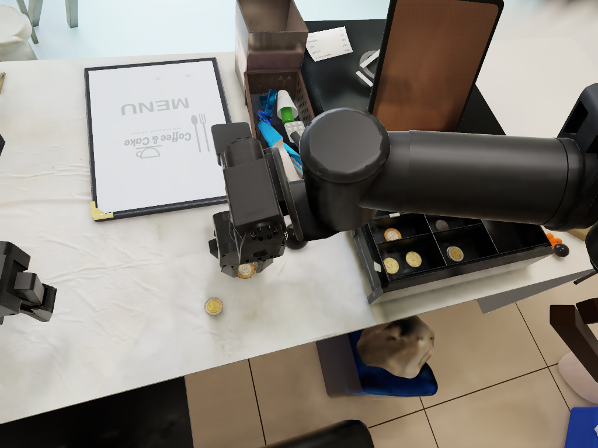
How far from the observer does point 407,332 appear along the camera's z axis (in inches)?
24.34

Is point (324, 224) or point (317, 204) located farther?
point (324, 224)

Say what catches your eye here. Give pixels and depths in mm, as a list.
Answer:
- white receipt [326, 39]: 682 mm
- white menu board [151, 129]: 653 mm
- brown basket [294, 77]: 707 mm

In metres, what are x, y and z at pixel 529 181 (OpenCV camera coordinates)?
(0.183, -0.034, 0.298)

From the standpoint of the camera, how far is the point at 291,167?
0.585 metres

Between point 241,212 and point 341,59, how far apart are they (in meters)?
0.484

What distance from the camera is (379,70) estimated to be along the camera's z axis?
54.2 centimetres

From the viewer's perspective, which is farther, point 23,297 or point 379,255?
point 379,255

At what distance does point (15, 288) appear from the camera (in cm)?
32.6

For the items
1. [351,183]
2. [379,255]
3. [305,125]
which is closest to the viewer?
[351,183]

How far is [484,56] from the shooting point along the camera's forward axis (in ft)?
1.825

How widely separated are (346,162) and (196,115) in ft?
1.516

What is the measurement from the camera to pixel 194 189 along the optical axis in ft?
2.018

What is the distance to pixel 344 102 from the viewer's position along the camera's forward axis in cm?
64.3

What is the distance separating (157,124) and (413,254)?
490 mm

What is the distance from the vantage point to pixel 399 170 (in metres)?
0.314

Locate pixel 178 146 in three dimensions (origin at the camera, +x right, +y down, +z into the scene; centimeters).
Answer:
(-20.7, -13.3, 64.7)

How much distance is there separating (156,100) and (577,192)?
25.47 inches
